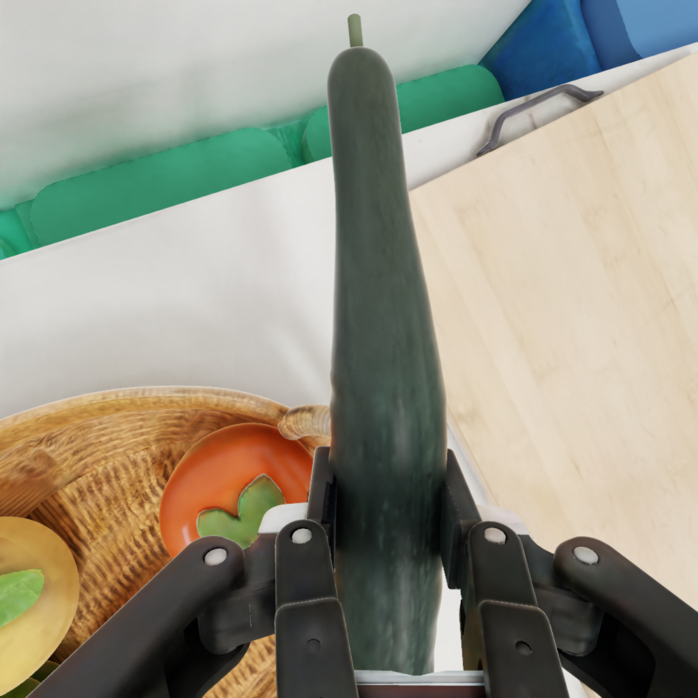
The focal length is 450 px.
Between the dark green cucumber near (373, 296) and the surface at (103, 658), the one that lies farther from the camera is the dark green cucumber near (373, 296).
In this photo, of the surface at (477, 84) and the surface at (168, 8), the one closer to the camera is the surface at (168, 8).
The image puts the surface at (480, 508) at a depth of 12 cm.
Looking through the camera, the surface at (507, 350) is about 33 cm away.
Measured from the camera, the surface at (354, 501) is 12 cm away.
